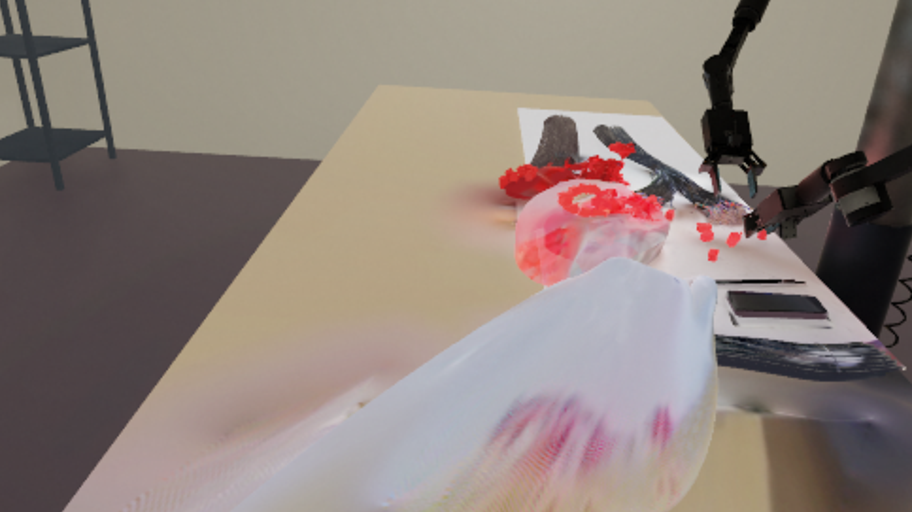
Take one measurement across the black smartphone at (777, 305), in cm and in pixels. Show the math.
Real size ≈ 17.2 cm
Endpoints: (728, 303), (825, 307)
Size in the image = √((825 - 728)² + (307 - 303)²) = 97 px
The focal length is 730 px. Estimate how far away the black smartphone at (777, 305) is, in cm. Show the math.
Distance from the camera = focal length × real size / size in the image = 730 × 17.2 / 97 = 129.4 cm
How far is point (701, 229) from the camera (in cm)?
162.6
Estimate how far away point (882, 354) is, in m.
1.140
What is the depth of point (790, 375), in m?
1.096
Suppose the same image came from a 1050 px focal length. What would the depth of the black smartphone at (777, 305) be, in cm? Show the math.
Distance from the camera = focal length × real size / size in the image = 1050 × 17.2 / 97 = 186.2 cm
